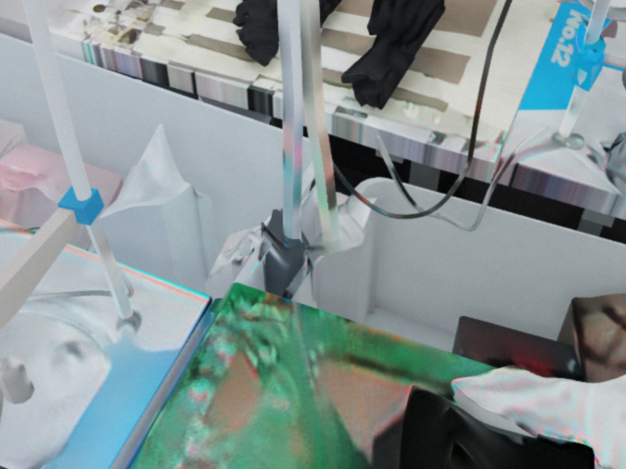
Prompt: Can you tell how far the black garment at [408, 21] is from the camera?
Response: 1.5 m

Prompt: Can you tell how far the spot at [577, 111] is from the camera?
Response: 1.4 m

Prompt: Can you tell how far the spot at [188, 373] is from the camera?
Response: 1.2 m

